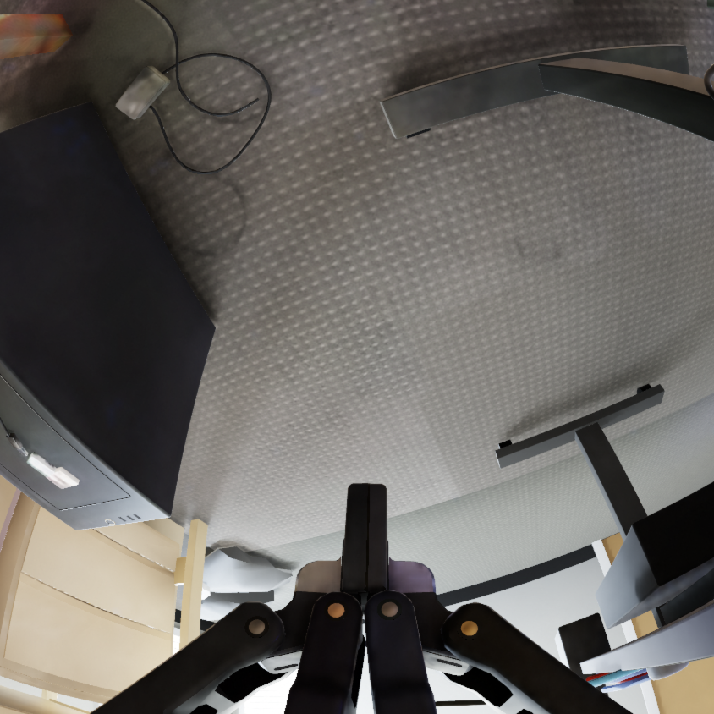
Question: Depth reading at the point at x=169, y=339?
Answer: The point at x=169, y=339 lies at roughly 64.1 cm from the camera.

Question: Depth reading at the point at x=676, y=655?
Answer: The point at x=676, y=655 lies at roughly 8.0 cm from the camera.

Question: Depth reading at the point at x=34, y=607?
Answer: The point at x=34, y=607 lies at roughly 69.2 cm from the camera.

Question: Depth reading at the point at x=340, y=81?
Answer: The point at x=340, y=81 lies at roughly 55.7 cm from the camera.

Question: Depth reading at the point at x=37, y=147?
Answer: The point at x=37, y=147 lies at roughly 37.3 cm from the camera.

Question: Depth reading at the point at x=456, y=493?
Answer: The point at x=456, y=493 lies at roughly 142.8 cm from the camera.

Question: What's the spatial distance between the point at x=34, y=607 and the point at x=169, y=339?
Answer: The distance from the point at x=34, y=607 to the point at x=169, y=339 is 88.5 cm.

